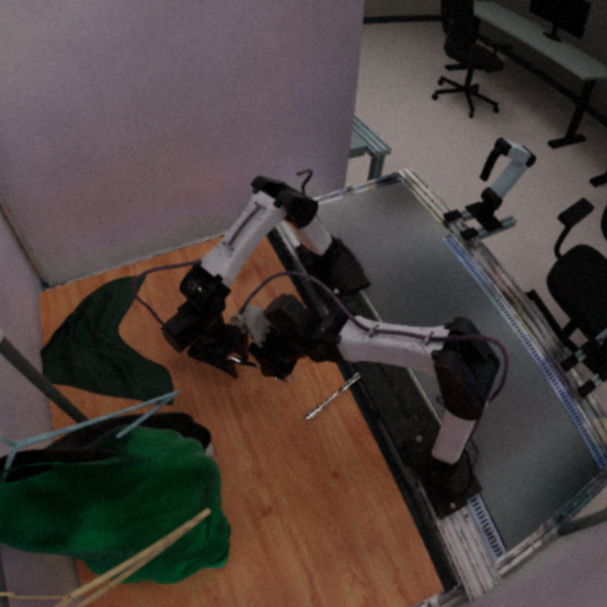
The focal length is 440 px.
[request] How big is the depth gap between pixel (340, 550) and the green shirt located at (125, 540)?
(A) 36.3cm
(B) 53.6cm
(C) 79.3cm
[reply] (A)
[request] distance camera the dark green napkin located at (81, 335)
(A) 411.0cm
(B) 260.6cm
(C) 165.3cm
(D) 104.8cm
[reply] (D)
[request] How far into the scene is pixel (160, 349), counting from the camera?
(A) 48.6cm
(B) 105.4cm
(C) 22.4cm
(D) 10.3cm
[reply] (B)
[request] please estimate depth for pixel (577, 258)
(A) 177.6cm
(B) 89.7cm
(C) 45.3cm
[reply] (A)
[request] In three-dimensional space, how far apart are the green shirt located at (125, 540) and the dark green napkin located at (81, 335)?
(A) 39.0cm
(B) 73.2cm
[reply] (B)
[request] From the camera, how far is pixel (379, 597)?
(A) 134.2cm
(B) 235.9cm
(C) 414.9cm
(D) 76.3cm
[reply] (D)
